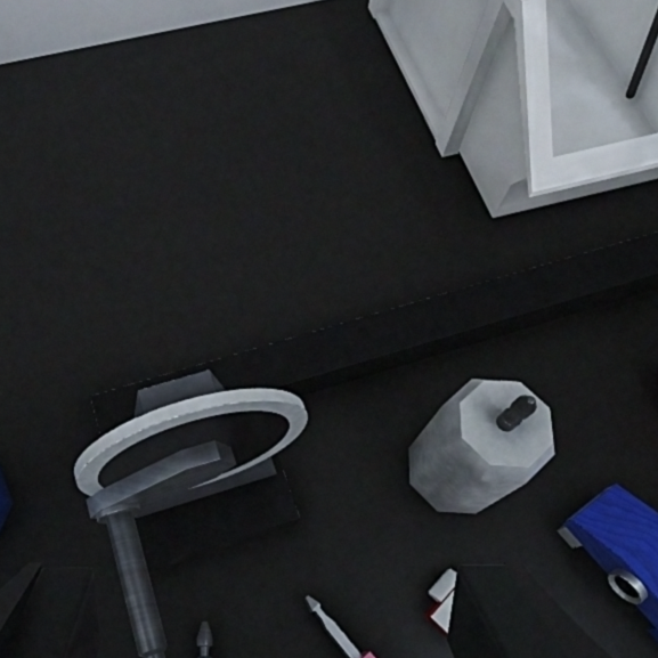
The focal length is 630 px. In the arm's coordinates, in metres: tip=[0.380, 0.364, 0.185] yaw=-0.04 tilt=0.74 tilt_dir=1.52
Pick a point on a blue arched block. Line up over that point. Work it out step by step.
Blue arched block: at (635, 566)
Going straight down, the gripper lands at: (261, 629)
Error right in the picture ~ 0.164 m
Error up in the picture ~ 0.026 m
Picture right, in the arm's axes = (cos(yaw), sin(yaw)) = (cos(-0.04), sin(-0.04)) = (0.999, -0.040)
Picture up, in the arm's axes = (-sin(yaw), cos(yaw)) = (0.040, 0.999)
Move = error right * picture right + error up * picture up = 0.164 * (0.999, -0.040) + 0.026 * (0.040, 0.999) = (0.165, 0.019) m
Goal = tip + move = (0.380, 0.364) + (0.165, 0.019) = (0.545, 0.383) m
Distance to move = sqrt(0.165**2 + 0.019**2) = 0.166 m
Lined up already (within 0.02 m)? 0.166 >= 0.02, so no
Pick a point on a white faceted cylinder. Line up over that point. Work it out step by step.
White faceted cylinder: at (462, 435)
Going straight down, the gripper lands at: (261, 629)
Error right in the picture ~ 0.081 m
Error up in the picture ~ 0.073 m
Picture right, in the arm's axes = (cos(yaw), sin(yaw)) = (cos(-0.04), sin(-0.04)) = (0.999, -0.040)
Picture up, in the arm's axes = (-sin(yaw), cos(yaw)) = (0.040, 0.999)
Move = error right * picture right + error up * picture up = 0.081 * (0.999, -0.040) + 0.073 * (0.040, 0.999) = (0.084, 0.070) m
Goal = tip + move = (0.380, 0.364) + (0.084, 0.070) = (0.464, 0.434) m
Distance to move = sqrt(0.084**2 + 0.070**2) = 0.109 m
Lined up already (within 0.02 m)? 0.109 >= 0.02, so no
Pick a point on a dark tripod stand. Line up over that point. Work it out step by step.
Dark tripod stand: at (640, 68)
Going straight down, the gripper lands at: (261, 629)
Error right in the picture ~ 0.234 m
Error up in the picture ~ 0.324 m
Picture right, in the arm's axes = (cos(yaw), sin(yaw)) = (cos(-0.04), sin(-0.04)) = (0.999, -0.040)
Picture up, in the arm's axes = (-sin(yaw), cos(yaw)) = (0.040, 0.999)
Move = error right * picture right + error up * picture up = 0.234 * (0.999, -0.040) + 0.324 * (0.040, 0.999) = (0.247, 0.314) m
Goal = tip + move = (0.380, 0.364) + (0.247, 0.314) = (0.627, 0.678) m
Distance to move = sqrt(0.247**2 + 0.314**2) = 0.400 m
Lined up already (within 0.02 m)? 0.400 >= 0.02, so no
